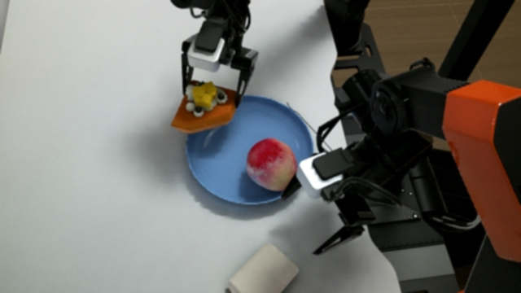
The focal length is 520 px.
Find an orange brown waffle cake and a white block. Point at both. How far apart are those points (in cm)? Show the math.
Orange brown waffle cake: pixel (209, 112), depth: about 77.5 cm
White block: pixel (254, 279), depth: about 69.5 cm
Difference across the image: about 23.8 cm
Depth difference = 77.5 - 69.5 = 8.0 cm
Straight-line distance = sqrt(difference across the image^2 + depth difference^2) = sqrt(23.8^2 + 8.0^2) = 25.1 cm
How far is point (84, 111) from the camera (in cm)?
86.0
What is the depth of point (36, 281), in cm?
71.0
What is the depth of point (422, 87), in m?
0.51
